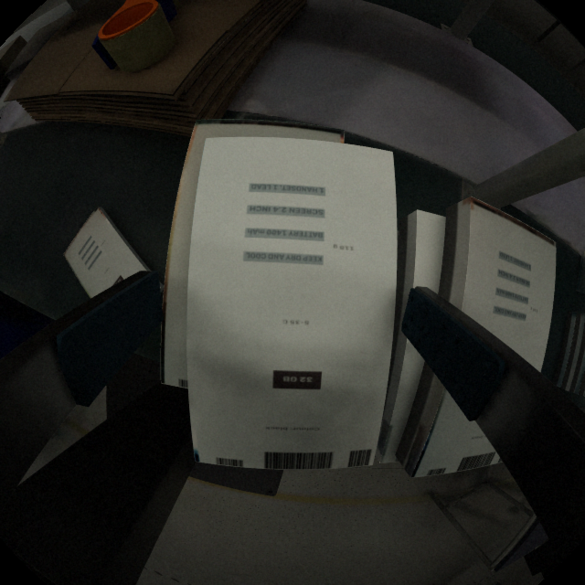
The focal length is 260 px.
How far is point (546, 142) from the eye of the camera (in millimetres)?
319

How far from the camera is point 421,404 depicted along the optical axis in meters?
0.123

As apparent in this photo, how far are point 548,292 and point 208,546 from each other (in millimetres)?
1730

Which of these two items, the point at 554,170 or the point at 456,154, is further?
the point at 456,154

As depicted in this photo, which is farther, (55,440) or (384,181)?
(55,440)

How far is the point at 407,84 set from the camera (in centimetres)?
30.4

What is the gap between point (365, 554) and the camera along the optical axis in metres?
0.950

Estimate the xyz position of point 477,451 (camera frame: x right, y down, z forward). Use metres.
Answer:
(0.111, 0.095, 0.110)

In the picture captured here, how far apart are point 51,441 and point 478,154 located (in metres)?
2.072

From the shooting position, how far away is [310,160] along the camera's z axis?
104 millimetres

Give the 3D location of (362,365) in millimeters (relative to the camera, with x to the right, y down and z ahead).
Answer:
(30, 31, 106)

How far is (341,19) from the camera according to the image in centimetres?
29.9

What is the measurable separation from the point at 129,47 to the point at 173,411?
54.3 cm

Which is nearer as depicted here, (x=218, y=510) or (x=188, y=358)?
(x=188, y=358)

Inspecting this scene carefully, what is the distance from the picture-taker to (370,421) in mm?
107

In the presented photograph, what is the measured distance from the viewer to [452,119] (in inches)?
12.11

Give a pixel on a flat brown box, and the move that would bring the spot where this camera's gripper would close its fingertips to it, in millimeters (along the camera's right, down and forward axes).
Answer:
(177, 116), offset (-133, -213, 149)

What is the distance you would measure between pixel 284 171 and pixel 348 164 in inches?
1.12
